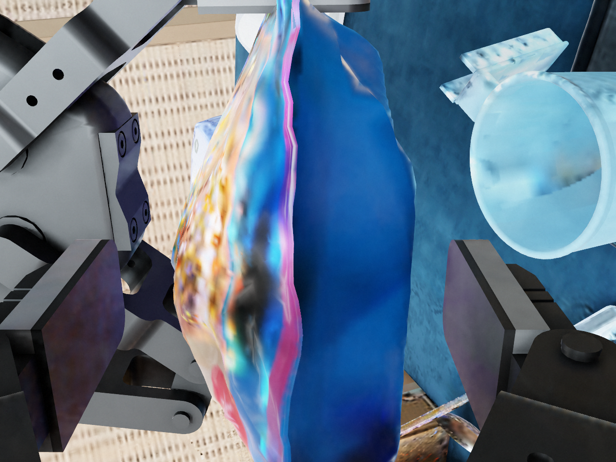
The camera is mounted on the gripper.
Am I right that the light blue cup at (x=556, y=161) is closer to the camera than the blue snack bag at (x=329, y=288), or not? no
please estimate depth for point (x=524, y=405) 0.067 meters
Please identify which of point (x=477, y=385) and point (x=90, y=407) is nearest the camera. point (x=477, y=385)
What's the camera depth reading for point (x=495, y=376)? 0.097 meters
